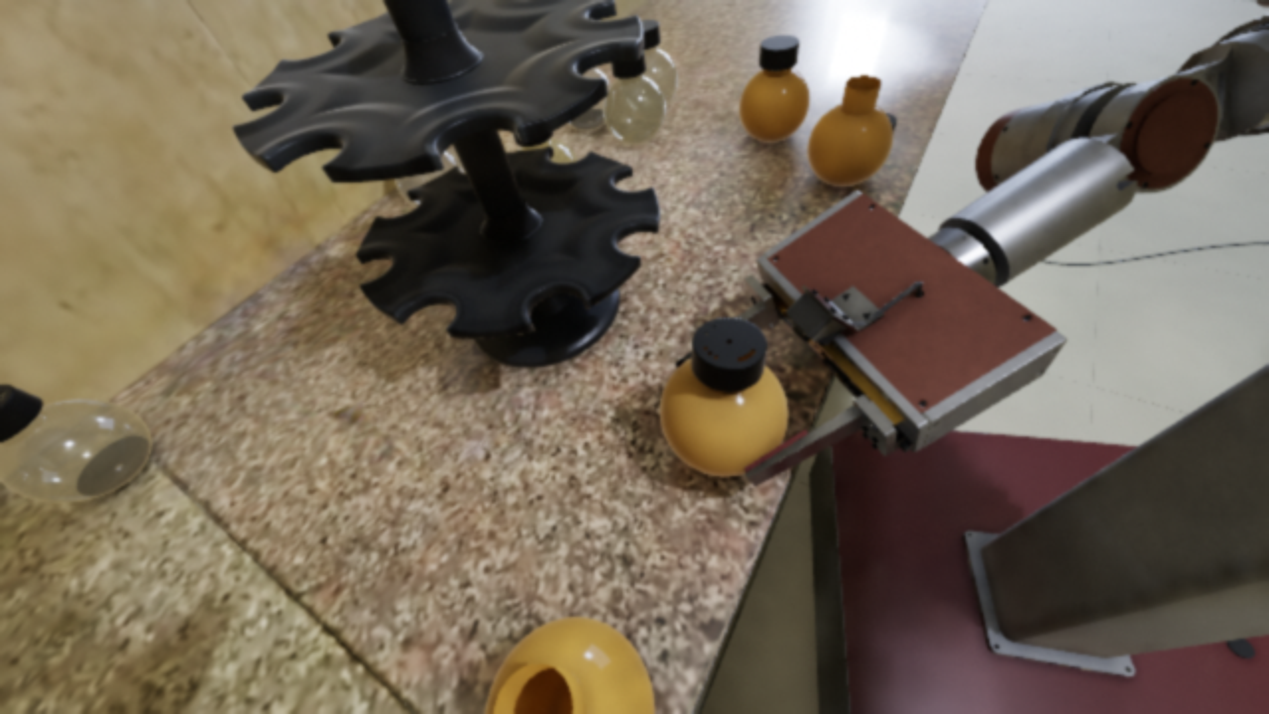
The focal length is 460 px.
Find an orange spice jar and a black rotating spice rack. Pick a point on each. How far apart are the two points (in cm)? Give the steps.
Orange spice jar: at (766, 100), depth ≈ 52.5 cm
Black rotating spice rack: at (455, 58), depth ≈ 26.7 cm
Offset in the image plane ≈ 27.9 cm
Depth offset = 52.5 - 26.7 = 25.8 cm
Total distance = sqrt(offset in the image plane^2 + depth offset^2) = sqrt(27.9^2 + 25.8^2) = 38.0 cm
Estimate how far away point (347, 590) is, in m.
0.312
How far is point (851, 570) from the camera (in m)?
0.779
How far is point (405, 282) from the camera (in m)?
0.332
